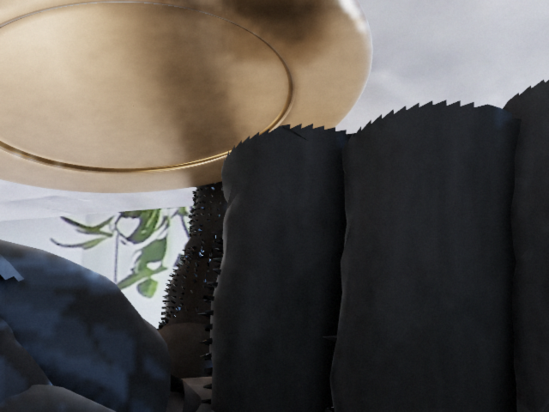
**Question:** Along the viewing direction, how far away is the point at x=347, y=19 in inches? A rough figure will do. Leave out the unit.
**Answer:** 4

**Question:** Along the viewing direction, how far away is the point at x=331, y=62 in inches? A rough figure will do. Leave out the unit.
**Answer:** 4

**Question:** Along the viewing direction, how far away is the point at x=198, y=9 in inches? A rough figure will do. Leave out the unit.
**Answer:** 3

**Question:** Along the viewing direction, how far away is the point at x=541, y=343 in inches? A rough figure will do. Leave out the unit.
**Answer:** 2

**Question:** Along the viewing direction, how far away is the point at x=255, y=109 in inches? A rough figure will do. Leave out the unit.
**Answer:** 5

**Question:** Along the viewing direction, how far away is the point at x=33, y=137 in inches? A rough figure will do. Leave out the unit.
**Answer:** 5

